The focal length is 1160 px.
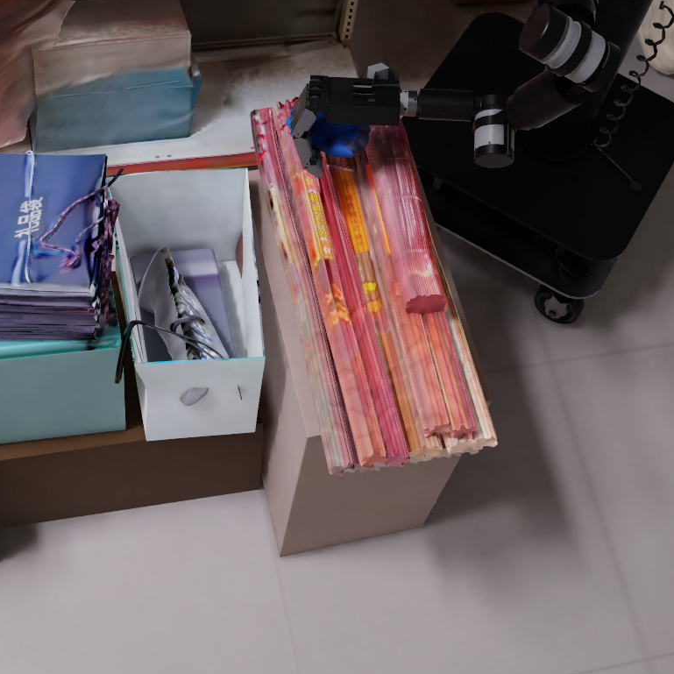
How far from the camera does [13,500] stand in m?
2.52

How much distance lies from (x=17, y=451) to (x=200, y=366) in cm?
49.4

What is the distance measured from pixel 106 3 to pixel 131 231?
2.366ft

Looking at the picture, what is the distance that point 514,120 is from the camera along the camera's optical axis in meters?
1.89

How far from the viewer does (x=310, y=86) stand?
1.97m

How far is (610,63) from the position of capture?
1.71m

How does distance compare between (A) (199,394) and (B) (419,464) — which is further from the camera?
(B) (419,464)

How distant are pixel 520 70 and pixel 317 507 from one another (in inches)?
50.57

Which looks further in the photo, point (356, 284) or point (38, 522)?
point (38, 522)

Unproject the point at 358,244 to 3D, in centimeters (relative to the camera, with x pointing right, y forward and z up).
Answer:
(3.9, 215.8, 17.1)

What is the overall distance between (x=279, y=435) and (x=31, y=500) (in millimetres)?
590

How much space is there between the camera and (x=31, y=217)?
1.98m

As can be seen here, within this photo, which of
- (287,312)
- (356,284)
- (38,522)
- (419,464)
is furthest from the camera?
(38,522)

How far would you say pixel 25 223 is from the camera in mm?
1972

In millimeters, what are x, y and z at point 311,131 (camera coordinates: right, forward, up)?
(-44, 2074, 363)

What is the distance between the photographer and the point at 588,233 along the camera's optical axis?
2.78 m

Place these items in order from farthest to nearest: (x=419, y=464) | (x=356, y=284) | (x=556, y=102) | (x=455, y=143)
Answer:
(x=455, y=143)
(x=419, y=464)
(x=356, y=284)
(x=556, y=102)

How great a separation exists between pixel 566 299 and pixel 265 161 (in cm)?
106.7

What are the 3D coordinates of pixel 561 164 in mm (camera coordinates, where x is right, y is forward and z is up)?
(552, 2867, 423)

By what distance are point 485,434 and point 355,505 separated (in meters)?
0.58

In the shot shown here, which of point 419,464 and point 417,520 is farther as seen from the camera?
point 417,520

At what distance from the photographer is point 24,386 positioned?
6.998 ft

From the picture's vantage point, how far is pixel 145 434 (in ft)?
7.67
